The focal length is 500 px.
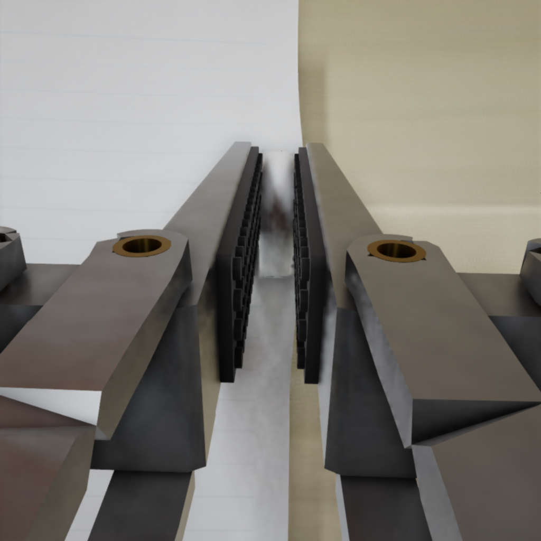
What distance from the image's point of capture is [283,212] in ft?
0.405

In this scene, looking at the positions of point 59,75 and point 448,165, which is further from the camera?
point 448,165

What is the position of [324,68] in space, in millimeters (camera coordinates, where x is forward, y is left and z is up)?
(194, -21, 78)

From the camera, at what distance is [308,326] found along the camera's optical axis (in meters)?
0.068

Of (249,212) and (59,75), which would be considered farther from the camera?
(59,75)

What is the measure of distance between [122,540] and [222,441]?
8.9 centimetres

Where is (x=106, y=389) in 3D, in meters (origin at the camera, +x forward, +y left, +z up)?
(0.032, 0.010, -0.008)

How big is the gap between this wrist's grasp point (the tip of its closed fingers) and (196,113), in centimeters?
3.6

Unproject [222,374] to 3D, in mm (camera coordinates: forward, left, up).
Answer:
(71, 7, -15)

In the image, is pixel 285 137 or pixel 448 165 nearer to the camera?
pixel 285 137

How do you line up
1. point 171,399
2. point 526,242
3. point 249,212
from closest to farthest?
point 171,399, point 249,212, point 526,242

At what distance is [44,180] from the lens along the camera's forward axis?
0.144m

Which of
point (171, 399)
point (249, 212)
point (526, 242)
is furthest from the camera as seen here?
point (526, 242)

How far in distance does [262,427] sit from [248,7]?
124mm

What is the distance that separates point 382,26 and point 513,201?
8.4cm

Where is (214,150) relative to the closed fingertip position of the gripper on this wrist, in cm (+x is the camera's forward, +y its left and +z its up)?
(1.2, 1.8, 1.2)

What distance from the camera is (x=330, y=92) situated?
0.193 meters

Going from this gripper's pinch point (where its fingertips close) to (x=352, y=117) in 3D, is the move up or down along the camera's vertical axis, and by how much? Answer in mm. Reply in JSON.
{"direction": "up", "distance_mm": 37}

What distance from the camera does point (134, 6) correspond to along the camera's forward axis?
0.150 m

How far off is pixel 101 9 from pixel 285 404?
0.422ft

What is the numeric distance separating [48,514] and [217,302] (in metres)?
0.043

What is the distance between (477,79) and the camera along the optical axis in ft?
0.629

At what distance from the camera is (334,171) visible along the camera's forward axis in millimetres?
102

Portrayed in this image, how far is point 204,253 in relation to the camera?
0.062 metres

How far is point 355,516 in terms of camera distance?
5.4 cm

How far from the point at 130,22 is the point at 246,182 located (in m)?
0.086

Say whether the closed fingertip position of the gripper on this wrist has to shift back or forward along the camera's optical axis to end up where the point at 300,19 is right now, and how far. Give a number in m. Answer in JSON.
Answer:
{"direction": "forward", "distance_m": 0.064}
